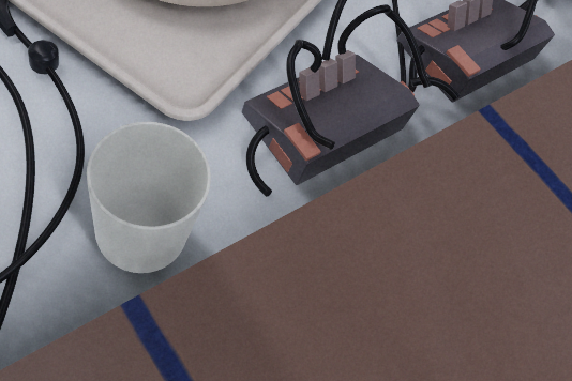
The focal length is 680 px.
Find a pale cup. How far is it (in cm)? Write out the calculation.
Pixel: (147, 184)
Opposite edges: (148, 122), (148, 272)
Apparent size = 272 - 122 = 150 px
True size ~ 8.7 cm
Depth = focal length * true size / apparent size = 680 * 8.7 / 150 = 39.4 cm
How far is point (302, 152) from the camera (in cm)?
42.4
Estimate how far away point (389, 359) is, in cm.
31.8
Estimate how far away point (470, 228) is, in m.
0.36
